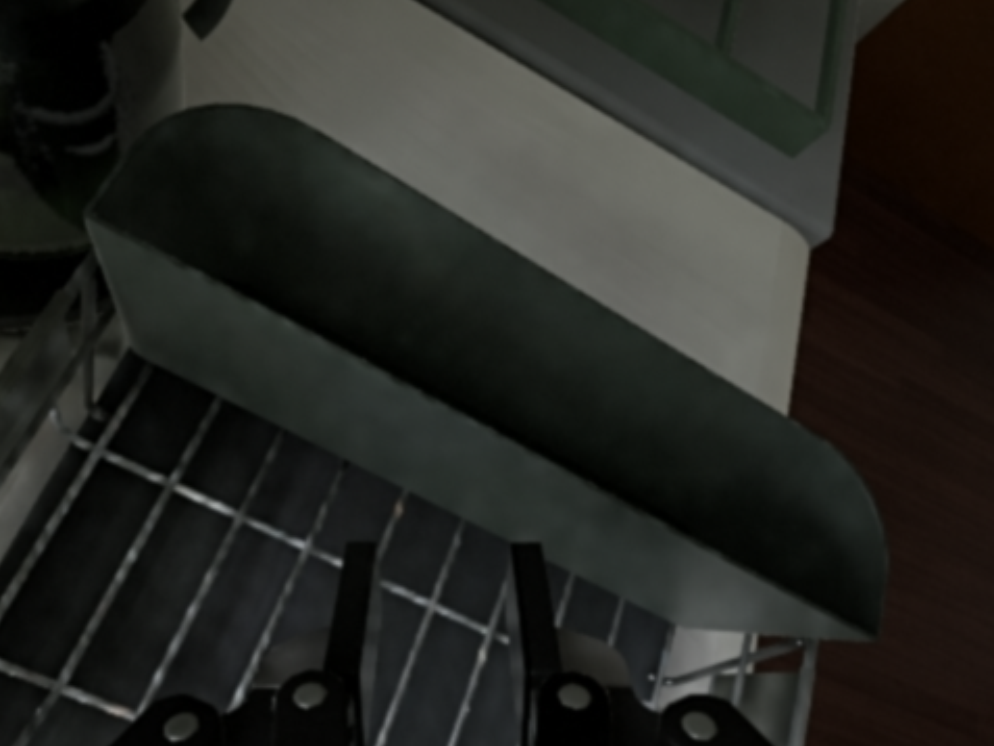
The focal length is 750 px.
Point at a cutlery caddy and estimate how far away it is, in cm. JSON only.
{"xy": [594, 461], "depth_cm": 36.3}
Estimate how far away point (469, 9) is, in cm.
48.7
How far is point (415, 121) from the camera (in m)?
0.456
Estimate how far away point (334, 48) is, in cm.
44.8
